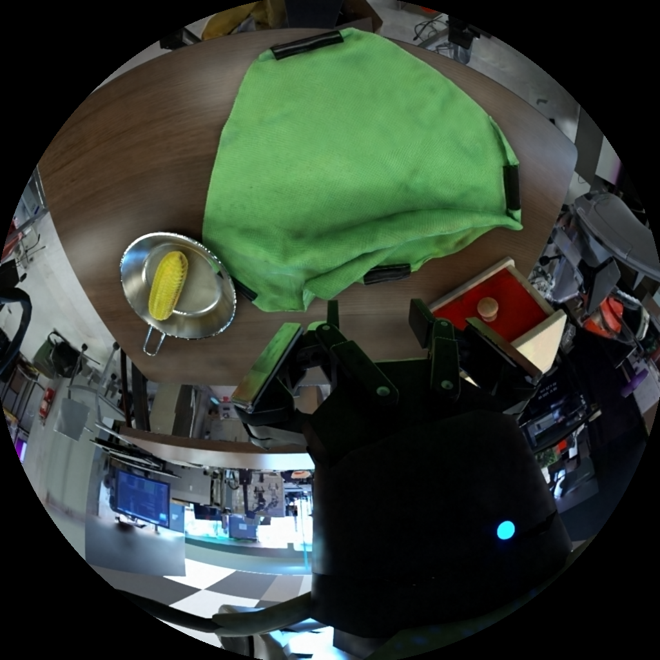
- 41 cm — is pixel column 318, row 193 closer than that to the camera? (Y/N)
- Y
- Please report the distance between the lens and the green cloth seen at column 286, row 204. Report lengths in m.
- 0.170 m
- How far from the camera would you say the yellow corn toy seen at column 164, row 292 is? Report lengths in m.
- 0.178 m
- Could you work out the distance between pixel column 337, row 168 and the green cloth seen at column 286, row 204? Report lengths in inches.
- 2.0 in
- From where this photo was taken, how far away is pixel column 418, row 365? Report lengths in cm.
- 10.1 cm
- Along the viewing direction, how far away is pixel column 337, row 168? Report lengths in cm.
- 15.1 cm
